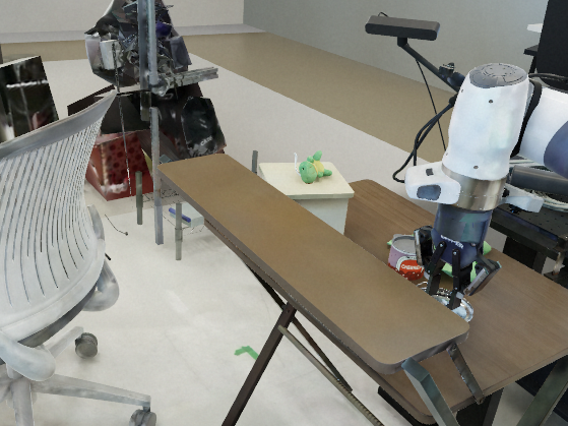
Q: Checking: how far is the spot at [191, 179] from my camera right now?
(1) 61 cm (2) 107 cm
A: 2
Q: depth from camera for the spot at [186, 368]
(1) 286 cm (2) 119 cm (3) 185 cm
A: 3
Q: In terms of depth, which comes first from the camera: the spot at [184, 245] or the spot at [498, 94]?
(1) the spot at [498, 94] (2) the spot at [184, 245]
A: 1
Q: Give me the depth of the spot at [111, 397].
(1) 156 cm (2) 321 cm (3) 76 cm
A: 1
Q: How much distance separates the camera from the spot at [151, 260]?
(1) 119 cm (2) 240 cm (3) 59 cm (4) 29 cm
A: 2
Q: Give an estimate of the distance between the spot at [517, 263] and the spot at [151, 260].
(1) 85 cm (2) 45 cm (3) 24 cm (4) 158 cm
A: 4
